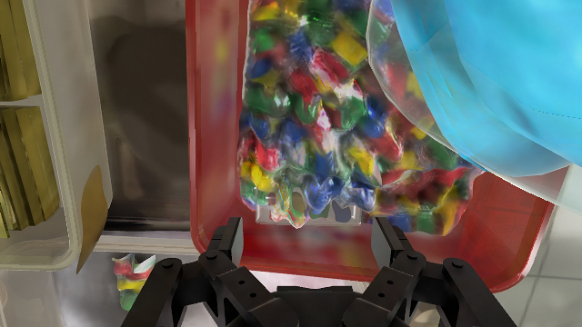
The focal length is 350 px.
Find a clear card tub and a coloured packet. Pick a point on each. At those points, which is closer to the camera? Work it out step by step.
Clear card tub: pixel (56, 49), depth ≈ 18.9 cm
Coloured packet: pixel (336, 153), depth ≈ 22.9 cm
Compare the depths: 18.9 < 22.9
Closer to the camera: clear card tub
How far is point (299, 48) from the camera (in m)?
0.207
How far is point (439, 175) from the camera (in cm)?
24.0
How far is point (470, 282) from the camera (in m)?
0.144
